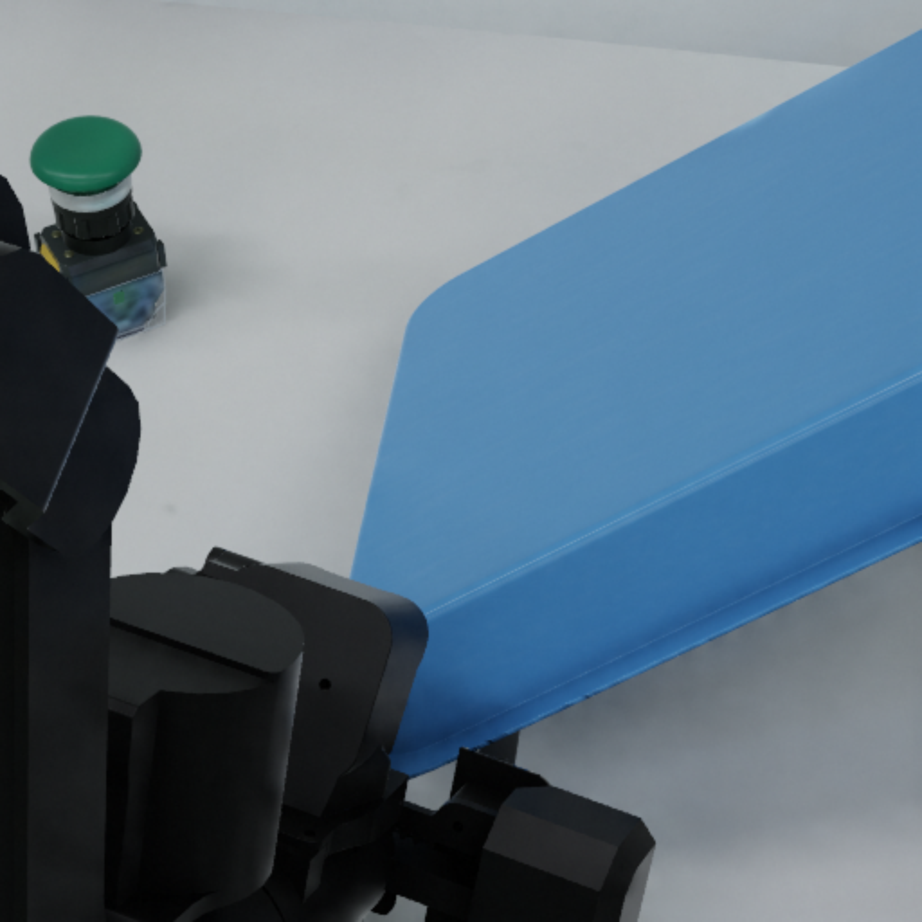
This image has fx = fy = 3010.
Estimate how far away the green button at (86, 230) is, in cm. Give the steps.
Physical size ≈ 4.1 cm
Edges: (34, 243), (145, 217)
Size in the image = sqrt((145 - 34)^2 + (243 - 217)^2) = 114 px
Depth = focal length * physical size / size in the image = 3010 * 4.1 / 114 = 108.3 cm
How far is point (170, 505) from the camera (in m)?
1.042
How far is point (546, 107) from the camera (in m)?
1.194
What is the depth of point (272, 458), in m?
1.057
